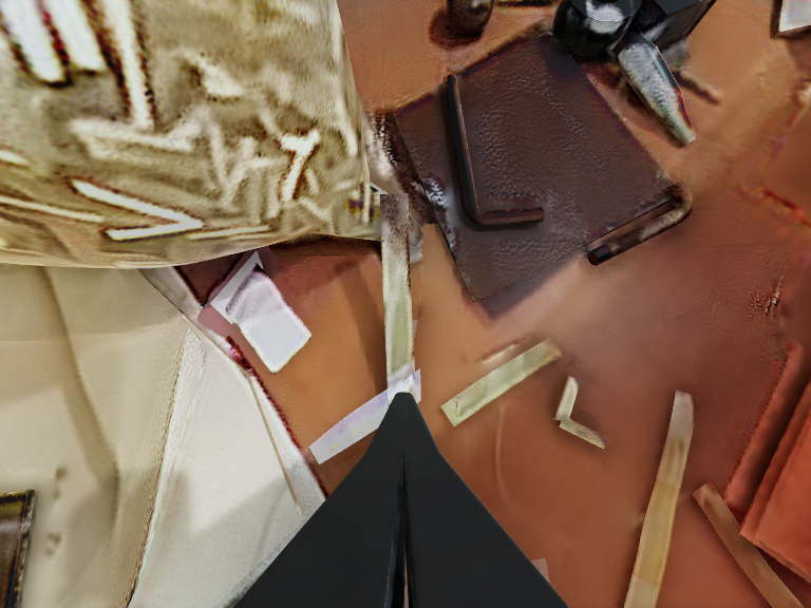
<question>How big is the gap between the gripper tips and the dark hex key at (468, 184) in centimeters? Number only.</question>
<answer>8.7</answer>
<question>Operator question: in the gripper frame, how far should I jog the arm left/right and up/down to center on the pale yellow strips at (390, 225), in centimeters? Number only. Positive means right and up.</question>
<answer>(-0.4, 4.7)</answer>
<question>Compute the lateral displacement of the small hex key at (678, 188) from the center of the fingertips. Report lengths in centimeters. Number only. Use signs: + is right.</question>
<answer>10.5</answer>
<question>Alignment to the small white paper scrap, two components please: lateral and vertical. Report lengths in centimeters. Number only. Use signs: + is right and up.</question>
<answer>(-4.5, 0.6)</answer>
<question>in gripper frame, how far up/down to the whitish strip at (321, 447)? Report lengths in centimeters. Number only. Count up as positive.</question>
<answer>-2.4</answer>
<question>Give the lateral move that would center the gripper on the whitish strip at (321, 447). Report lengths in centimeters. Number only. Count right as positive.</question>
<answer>-2.9</answer>
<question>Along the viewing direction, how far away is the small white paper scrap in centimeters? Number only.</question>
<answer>13.8</answer>
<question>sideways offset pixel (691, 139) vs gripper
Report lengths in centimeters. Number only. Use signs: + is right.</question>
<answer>11.8</answer>
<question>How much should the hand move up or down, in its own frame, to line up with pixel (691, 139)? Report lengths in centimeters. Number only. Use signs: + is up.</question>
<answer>6.6</answer>
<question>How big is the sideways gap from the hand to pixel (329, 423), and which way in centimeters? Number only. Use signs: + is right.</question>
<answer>-2.6</answer>
